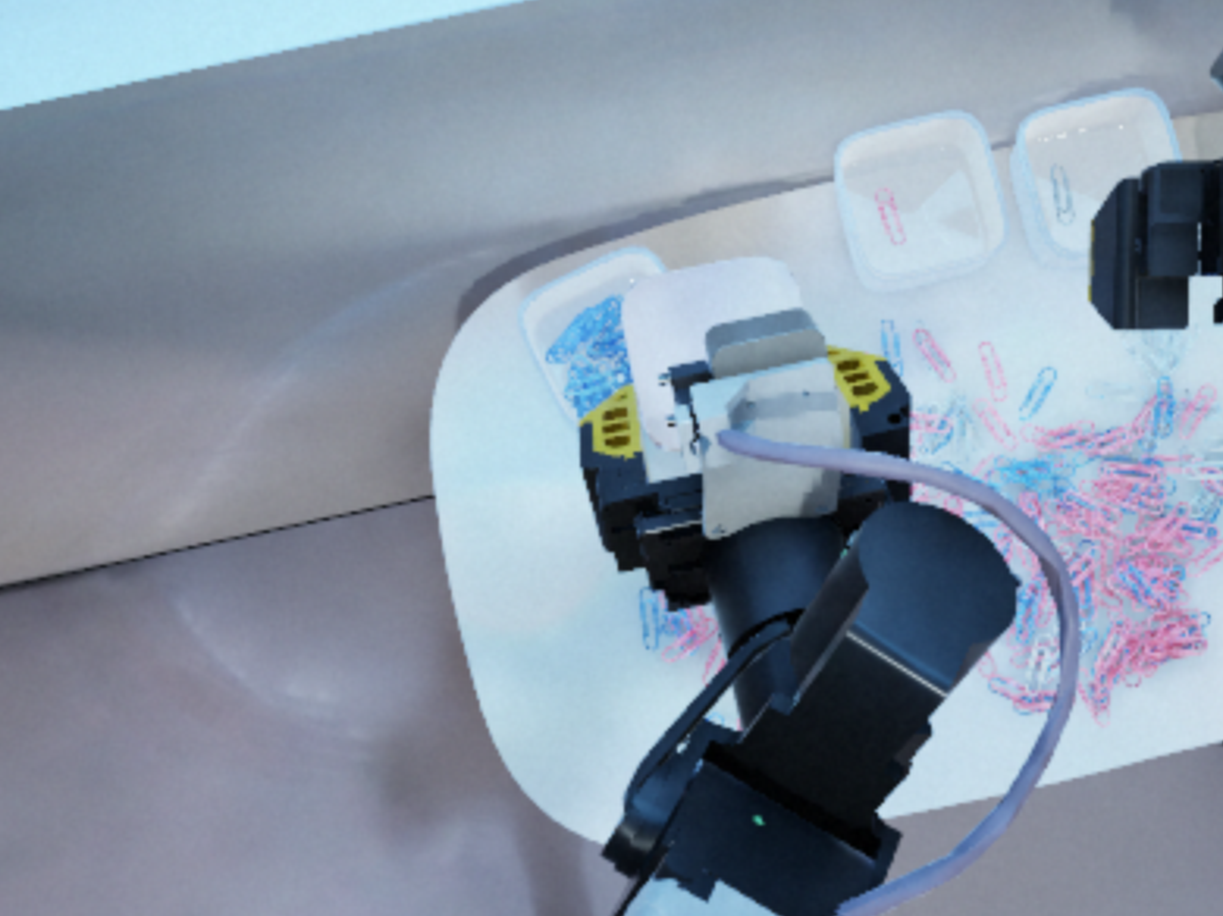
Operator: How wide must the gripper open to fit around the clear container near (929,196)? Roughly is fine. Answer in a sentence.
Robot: The clear container near (929,196) is approximately 8 cm in width.
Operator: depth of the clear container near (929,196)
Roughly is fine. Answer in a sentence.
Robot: The distance between the lens and the clear container near (929,196) is 72 cm.
